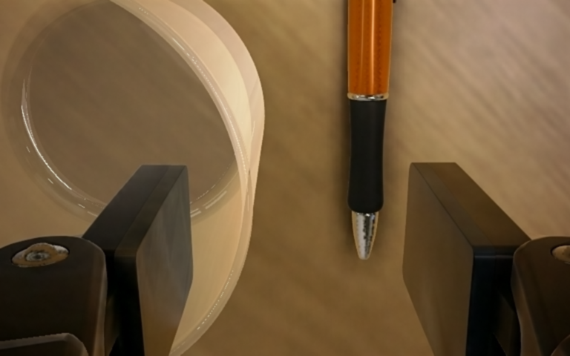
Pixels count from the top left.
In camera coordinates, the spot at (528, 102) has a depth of 19.2 centimetres.
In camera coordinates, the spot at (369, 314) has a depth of 21.3 centimetres.
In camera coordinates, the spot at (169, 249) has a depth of 8.6 centimetres.
